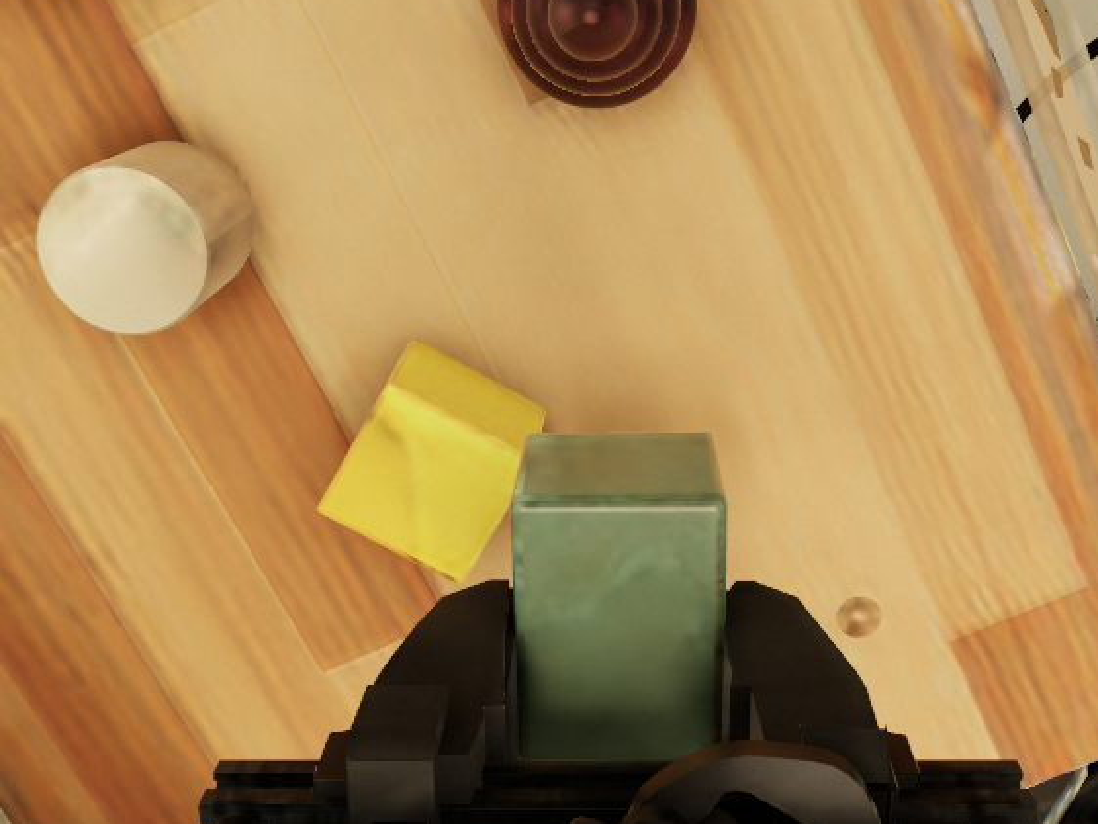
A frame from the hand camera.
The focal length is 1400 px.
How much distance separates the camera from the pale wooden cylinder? 231 mm
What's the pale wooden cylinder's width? 39 mm
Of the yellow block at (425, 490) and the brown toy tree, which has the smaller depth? the brown toy tree
